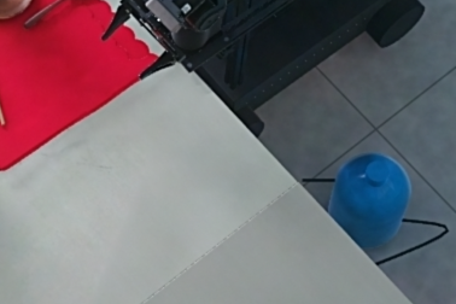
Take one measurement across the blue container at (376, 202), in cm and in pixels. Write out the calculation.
Physical span ≈ 16.8 cm
Endpoints: (333, 188), (405, 212)
Apparent span = √((405 − 333)² + (212 − 188)²) = 76 px
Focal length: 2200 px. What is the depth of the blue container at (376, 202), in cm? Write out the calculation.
Depth = focal length × physical span ÷ apparent span = 2200 × 16.8 ÷ 76 = 486.3 cm
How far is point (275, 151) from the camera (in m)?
5.125
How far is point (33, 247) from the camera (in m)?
4.226
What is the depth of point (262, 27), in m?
4.954
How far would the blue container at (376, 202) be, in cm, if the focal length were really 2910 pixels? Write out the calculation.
Depth = focal length × physical span ÷ apparent span = 2910 × 16.8 ÷ 76 = 643.3 cm
